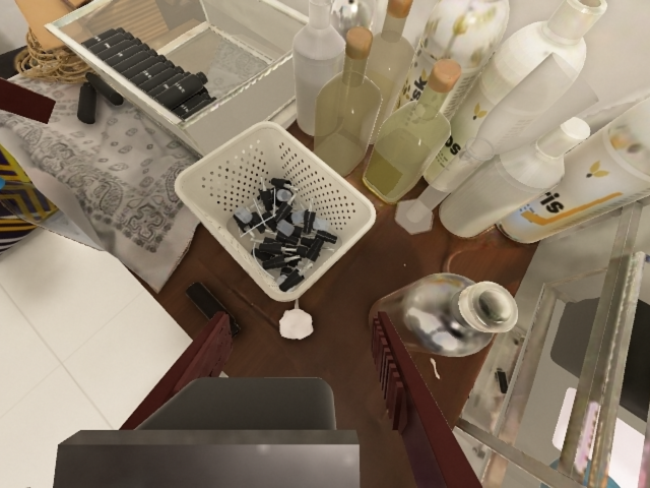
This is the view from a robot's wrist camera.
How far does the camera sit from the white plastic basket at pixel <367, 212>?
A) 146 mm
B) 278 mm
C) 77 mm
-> B) 278 mm
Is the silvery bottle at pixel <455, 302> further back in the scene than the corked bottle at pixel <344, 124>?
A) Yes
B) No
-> B) No
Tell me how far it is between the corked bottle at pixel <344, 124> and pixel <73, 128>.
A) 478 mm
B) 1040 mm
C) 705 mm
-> A) 478 mm
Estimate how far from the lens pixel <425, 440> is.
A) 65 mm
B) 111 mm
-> A) 65 mm
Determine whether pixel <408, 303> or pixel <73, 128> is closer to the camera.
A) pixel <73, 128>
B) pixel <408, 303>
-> B) pixel <408, 303>
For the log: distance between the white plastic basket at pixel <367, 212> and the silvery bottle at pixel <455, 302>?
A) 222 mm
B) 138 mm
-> B) 138 mm
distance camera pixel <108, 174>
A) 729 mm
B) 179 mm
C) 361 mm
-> C) 361 mm
